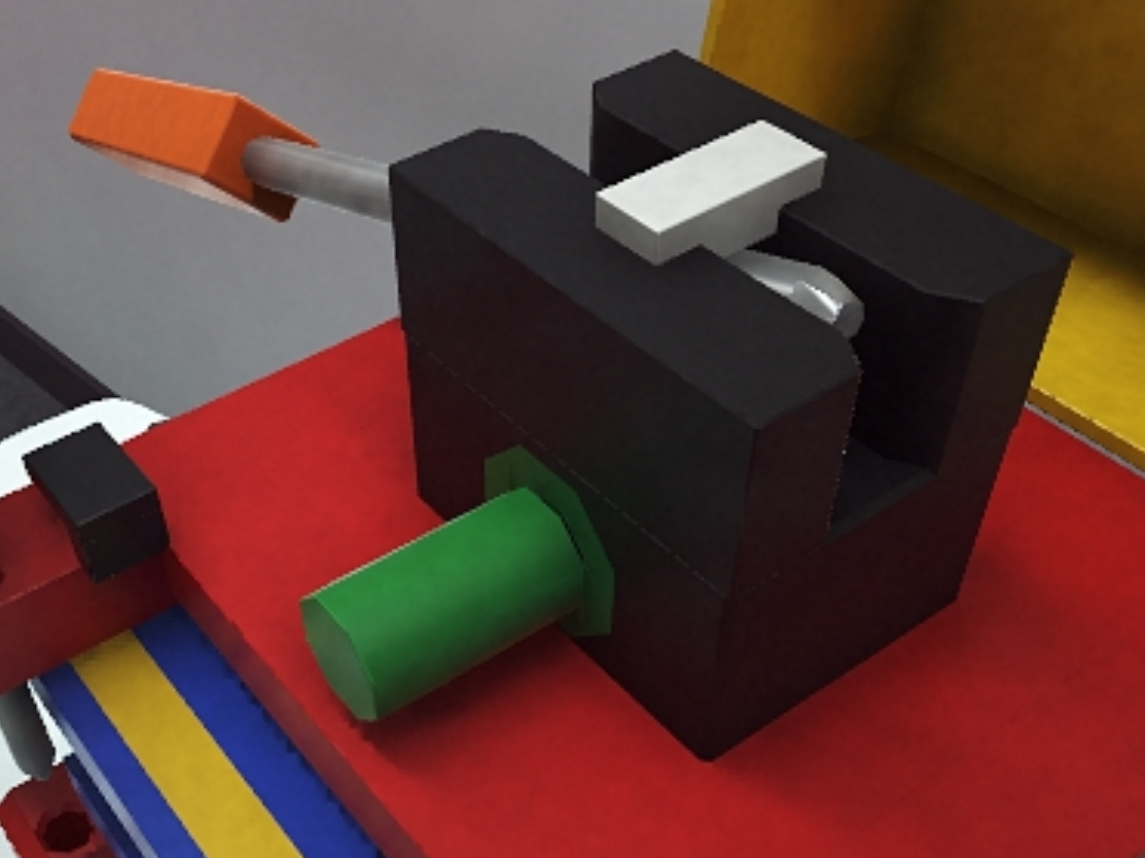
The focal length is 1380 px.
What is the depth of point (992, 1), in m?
0.24
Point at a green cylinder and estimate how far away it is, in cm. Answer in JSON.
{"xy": [498, 600], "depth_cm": 15.8}
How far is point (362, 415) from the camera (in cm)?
20.8
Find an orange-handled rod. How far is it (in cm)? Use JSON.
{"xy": [242, 165], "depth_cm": 24.2}
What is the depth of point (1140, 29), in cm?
22.3
